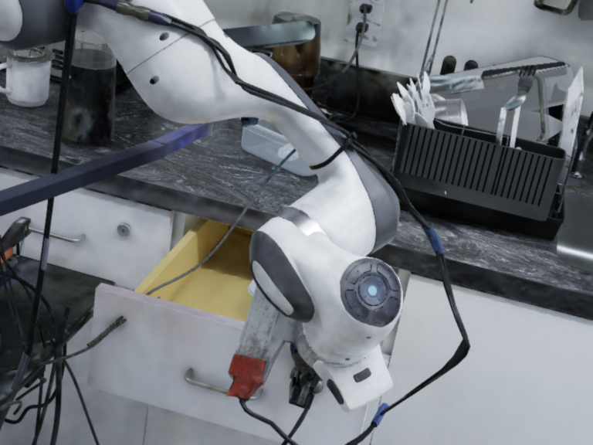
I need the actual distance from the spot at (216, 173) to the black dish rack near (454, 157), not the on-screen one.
Roughly 0.4 m in a straight line.
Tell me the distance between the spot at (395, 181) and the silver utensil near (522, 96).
Roughly 0.5 m in a straight line.
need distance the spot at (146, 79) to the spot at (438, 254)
It comes to 0.4 m.
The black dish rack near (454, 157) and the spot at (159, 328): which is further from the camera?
Probably the black dish rack near (454, 157).
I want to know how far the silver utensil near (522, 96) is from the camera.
Depth: 1.6 m.
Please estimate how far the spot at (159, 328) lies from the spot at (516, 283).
They're about 0.5 m apart.
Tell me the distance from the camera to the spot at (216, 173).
It's about 1.7 m away.
